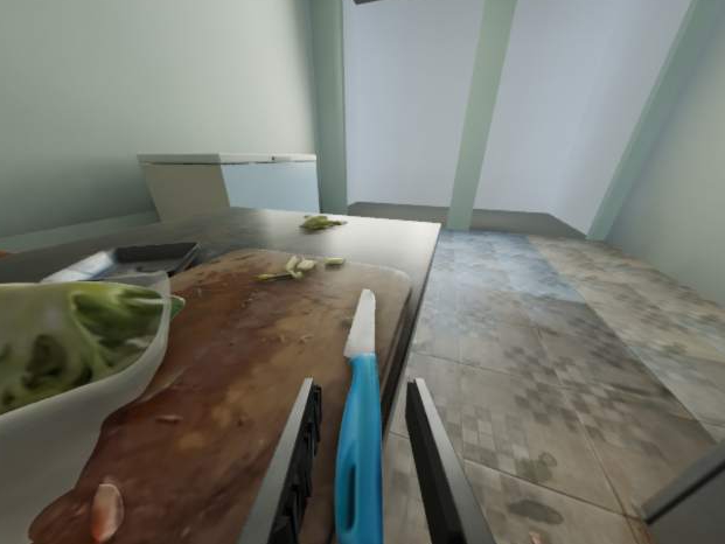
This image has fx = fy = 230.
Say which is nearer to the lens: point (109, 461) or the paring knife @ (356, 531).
the paring knife @ (356, 531)
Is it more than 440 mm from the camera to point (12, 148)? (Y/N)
Y
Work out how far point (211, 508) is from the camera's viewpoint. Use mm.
around 97 mm
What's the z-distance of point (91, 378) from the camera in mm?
around 135 mm
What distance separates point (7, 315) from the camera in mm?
around 124 mm
